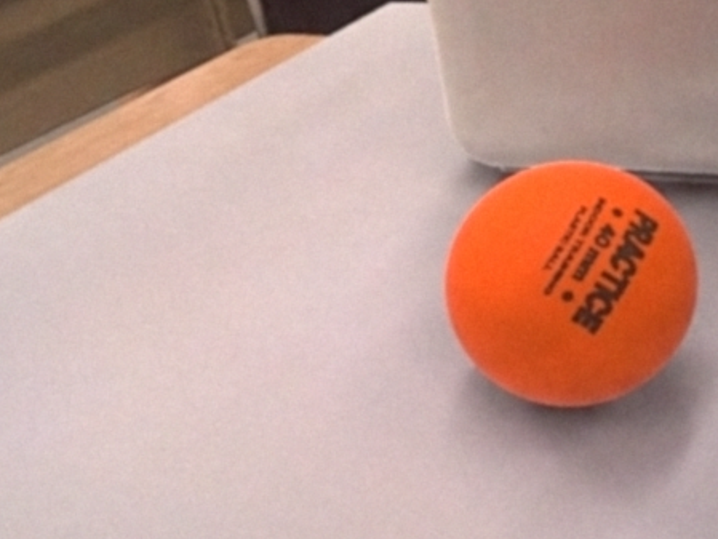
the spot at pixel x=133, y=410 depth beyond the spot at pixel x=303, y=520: 3.0 cm
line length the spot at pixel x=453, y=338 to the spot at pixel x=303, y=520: 4.9 cm
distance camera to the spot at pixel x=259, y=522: 10.8 cm
